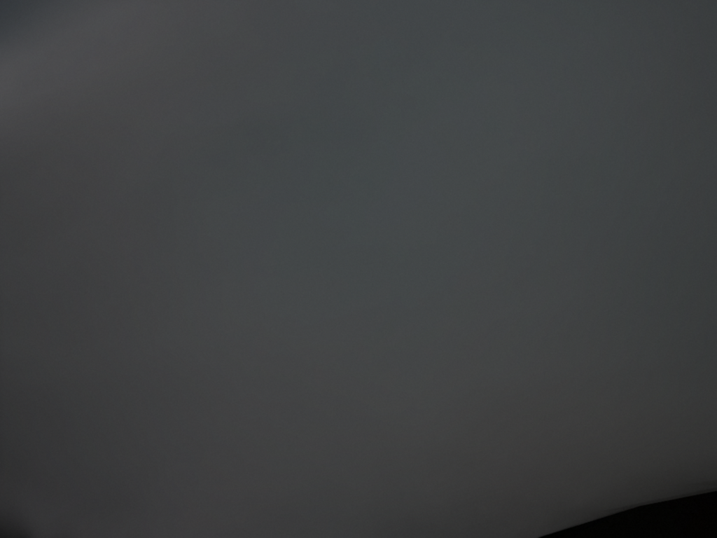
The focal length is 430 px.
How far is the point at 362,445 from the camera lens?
0.050 metres

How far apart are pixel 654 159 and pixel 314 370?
50 millimetres

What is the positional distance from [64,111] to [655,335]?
8.7 cm

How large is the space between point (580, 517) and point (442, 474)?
0.054 ft

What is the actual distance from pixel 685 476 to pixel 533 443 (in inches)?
0.67

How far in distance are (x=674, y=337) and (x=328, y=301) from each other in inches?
1.60

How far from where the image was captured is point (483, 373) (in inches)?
1.99

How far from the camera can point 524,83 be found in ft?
0.198

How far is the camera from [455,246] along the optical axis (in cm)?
5.5

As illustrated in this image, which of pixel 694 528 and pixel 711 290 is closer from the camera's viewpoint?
pixel 711 290

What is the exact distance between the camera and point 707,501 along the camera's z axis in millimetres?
310

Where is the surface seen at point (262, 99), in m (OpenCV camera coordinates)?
(-0.014, -0.025, 0.064)

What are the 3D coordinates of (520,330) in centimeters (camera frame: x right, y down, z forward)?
(1.9, 0.7, 5.1)

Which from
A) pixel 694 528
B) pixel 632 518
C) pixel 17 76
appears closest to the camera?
pixel 17 76

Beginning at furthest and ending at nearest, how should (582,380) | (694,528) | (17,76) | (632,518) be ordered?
(632,518) → (694,528) → (17,76) → (582,380)

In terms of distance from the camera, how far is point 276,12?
7.1 cm

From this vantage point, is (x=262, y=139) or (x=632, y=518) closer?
(x=262, y=139)

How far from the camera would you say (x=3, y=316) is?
0.053 meters

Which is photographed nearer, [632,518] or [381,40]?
[381,40]

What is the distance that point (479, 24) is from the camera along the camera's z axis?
65 mm

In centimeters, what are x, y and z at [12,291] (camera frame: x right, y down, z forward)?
(-4.4, 0.3, 5.4)

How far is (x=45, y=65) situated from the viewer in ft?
0.239

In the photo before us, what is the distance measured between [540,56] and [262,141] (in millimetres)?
41
